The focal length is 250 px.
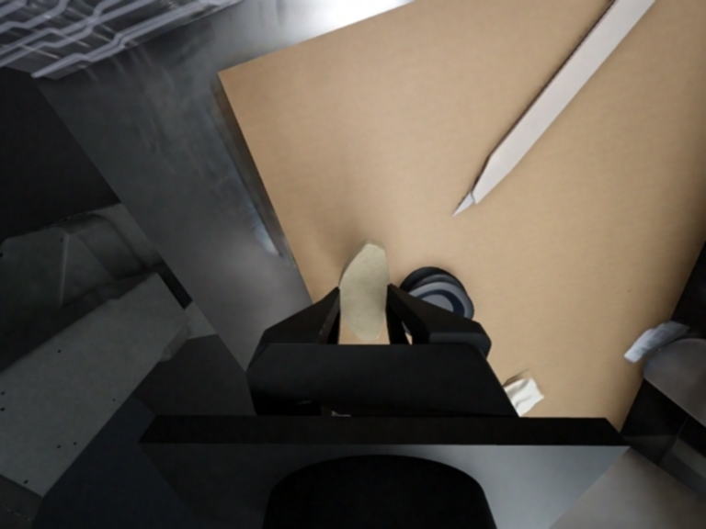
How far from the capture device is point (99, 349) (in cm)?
47.6

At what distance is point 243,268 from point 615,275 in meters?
0.325

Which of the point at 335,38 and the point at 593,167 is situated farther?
the point at 593,167

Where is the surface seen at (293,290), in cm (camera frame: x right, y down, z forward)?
(-5.5, 2.4, 23.0)

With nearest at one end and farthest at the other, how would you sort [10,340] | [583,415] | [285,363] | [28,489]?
[285,363] → [583,415] → [28,489] → [10,340]

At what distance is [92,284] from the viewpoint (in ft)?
2.114

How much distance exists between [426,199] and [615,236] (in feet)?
0.519

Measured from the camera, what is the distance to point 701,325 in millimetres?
248

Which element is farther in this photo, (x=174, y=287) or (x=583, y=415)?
(x=174, y=287)

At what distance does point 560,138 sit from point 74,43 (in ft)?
0.954

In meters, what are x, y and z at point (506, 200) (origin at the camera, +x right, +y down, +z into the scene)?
(0.115, -0.048, 0.186)

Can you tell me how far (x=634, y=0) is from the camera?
0.130 meters

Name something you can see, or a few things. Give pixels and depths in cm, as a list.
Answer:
- beige block [356,300]: 15.0 cm

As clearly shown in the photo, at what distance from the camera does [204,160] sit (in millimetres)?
178

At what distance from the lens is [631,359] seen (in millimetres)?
263

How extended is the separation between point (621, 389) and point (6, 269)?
122.8 centimetres

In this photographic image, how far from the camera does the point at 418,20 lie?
13.9cm

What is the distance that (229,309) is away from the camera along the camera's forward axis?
0.792ft
